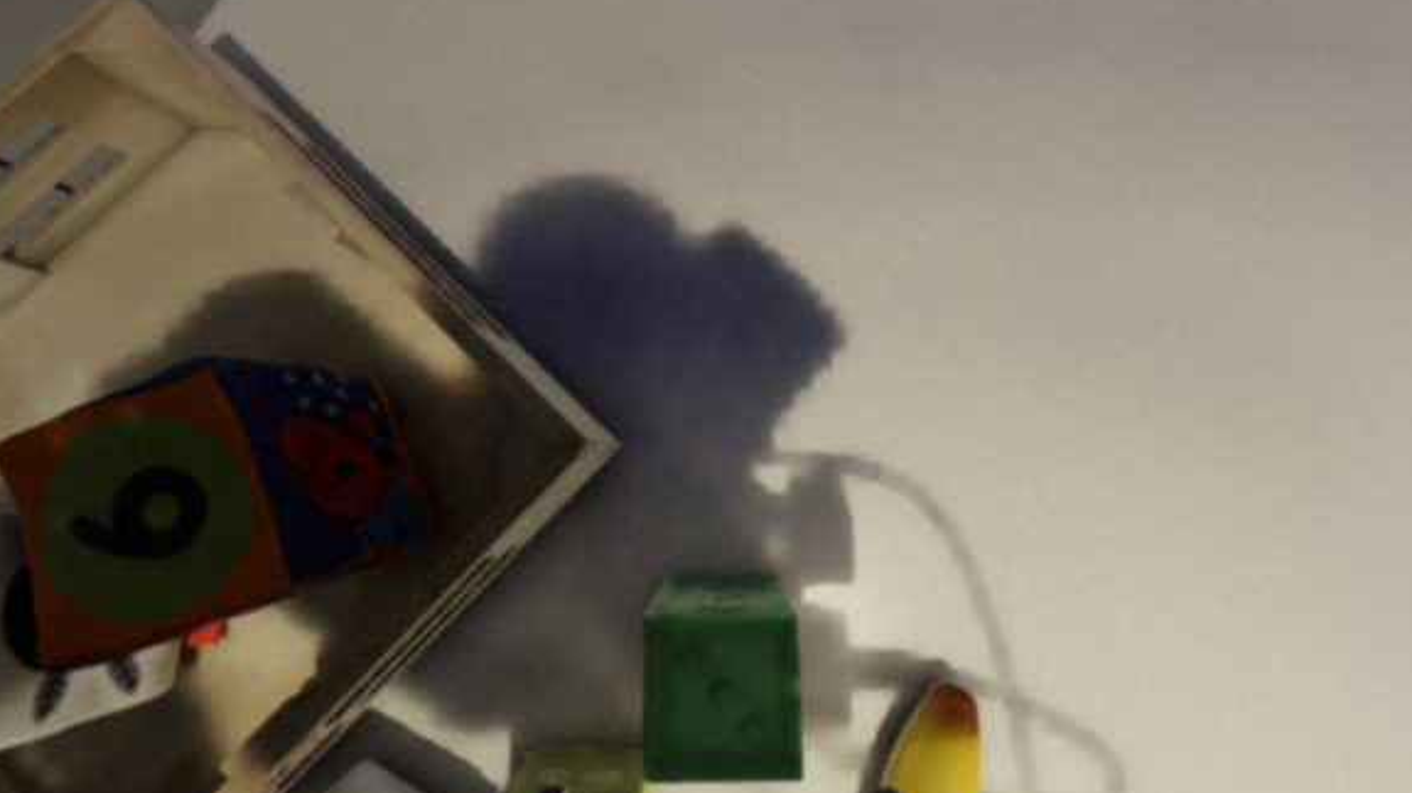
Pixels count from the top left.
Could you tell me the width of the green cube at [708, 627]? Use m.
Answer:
Somewhere near 0.054 m.
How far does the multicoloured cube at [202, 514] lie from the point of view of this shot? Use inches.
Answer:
The depth is 5.6 in.
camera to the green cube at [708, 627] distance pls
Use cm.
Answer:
About 16.4 cm.
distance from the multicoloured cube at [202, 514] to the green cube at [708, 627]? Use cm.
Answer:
I get 16.0 cm.
